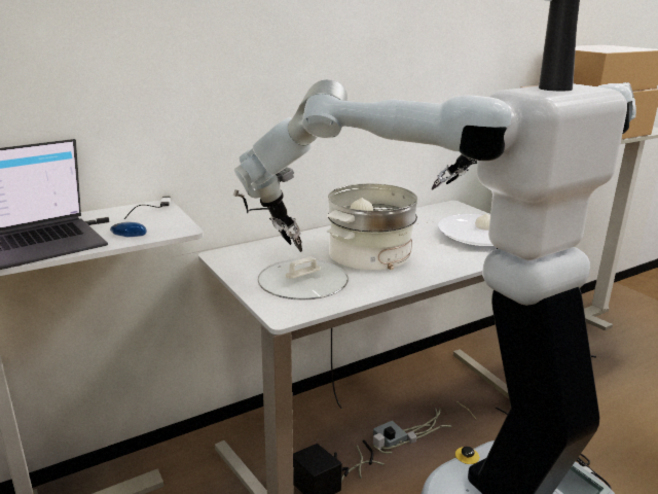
From where the picture was taken, the clear glass lid at [303, 280] is about 1.81 m away.
A string stretched from the mouse at [128, 225] to the silver steamer at [386, 220] would measure 0.76 m.
The depth of the silver steamer at [386, 220] is 1.84 m.
Between the mouse at [128, 225] and the white plate at [467, 231], the one closer to the camera is the mouse.
The straight-line distance between the white plate at [467, 231] and the clear glass lid at [303, 280] is 0.76 m.
The image puts point [350, 481] at a depth of 2.07 m.
